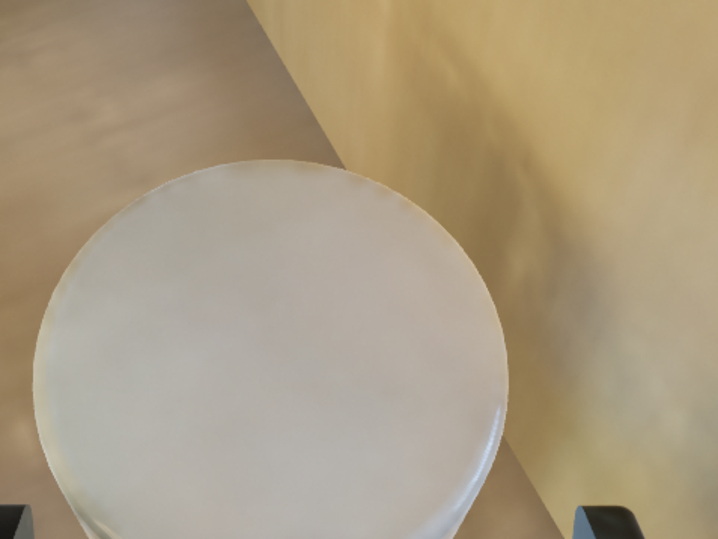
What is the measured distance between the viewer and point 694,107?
0.141m

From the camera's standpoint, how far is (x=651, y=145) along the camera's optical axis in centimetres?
15.3

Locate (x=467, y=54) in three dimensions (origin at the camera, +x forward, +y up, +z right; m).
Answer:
(0.193, 0.035, 0.018)

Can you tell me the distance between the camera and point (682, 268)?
0.159m

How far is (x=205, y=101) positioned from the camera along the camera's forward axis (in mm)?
292

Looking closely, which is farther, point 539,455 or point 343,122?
point 343,122

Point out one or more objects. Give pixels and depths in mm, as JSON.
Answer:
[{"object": "white cylinder", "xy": [214, 387], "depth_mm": 158}]

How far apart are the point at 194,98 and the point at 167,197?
125 mm

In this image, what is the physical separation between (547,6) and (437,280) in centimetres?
4.1

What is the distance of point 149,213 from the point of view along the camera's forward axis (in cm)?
17.0

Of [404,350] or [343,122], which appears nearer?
[404,350]

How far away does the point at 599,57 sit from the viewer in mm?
156

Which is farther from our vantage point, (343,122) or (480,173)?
(343,122)

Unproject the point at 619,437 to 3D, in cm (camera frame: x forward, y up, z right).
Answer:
(20.1, -2.8, 4.3)

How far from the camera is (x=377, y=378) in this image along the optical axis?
0.160m

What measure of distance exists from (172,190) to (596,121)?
0.061 metres

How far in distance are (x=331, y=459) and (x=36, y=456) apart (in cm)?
11.5

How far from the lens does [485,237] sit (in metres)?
0.219
